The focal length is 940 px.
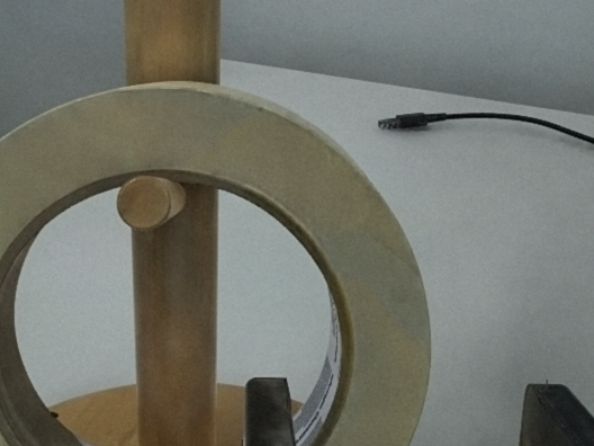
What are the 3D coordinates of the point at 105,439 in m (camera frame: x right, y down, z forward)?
(-0.066, 0.075, 0.322)

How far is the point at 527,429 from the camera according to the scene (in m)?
0.17

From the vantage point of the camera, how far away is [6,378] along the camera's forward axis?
0.694ft

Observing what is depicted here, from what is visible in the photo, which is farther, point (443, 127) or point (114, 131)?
point (443, 127)

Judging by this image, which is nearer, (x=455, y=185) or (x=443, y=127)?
(x=455, y=185)

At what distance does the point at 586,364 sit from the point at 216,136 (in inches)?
10.51

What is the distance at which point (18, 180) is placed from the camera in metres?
0.19

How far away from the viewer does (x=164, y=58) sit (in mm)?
214

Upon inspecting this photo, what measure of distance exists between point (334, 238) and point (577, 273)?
315 millimetres

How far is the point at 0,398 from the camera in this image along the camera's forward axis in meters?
0.20

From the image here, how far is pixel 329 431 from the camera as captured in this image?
20.9cm

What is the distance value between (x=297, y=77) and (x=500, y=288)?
36.3 cm

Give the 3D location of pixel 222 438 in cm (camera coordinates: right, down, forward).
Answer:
(-2.6, 7.5, 32.6)

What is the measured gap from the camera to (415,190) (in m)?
0.57

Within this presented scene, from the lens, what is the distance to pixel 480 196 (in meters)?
0.57

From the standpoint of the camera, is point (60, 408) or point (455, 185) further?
point (455, 185)

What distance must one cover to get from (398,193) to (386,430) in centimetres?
36.7
